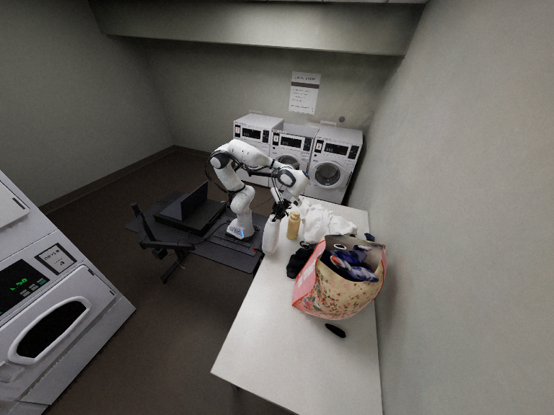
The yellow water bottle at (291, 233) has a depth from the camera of 143 cm.
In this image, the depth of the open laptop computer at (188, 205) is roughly 149 cm.
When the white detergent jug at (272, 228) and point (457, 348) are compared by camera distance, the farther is the white detergent jug at (272, 228).
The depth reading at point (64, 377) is 135 cm.
